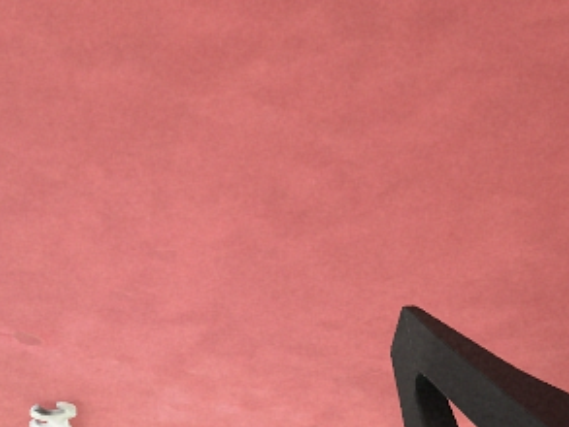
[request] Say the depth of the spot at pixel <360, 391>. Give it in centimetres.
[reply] 42.6
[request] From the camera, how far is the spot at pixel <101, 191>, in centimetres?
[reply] 23.8
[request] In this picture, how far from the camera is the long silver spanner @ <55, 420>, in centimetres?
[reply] 41.7
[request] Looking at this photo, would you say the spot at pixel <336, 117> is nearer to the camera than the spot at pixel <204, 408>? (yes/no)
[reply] Yes.
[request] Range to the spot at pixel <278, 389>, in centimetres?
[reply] 41.4
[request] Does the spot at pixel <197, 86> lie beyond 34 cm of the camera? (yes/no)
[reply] No.
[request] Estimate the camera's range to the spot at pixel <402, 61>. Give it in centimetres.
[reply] 20.4
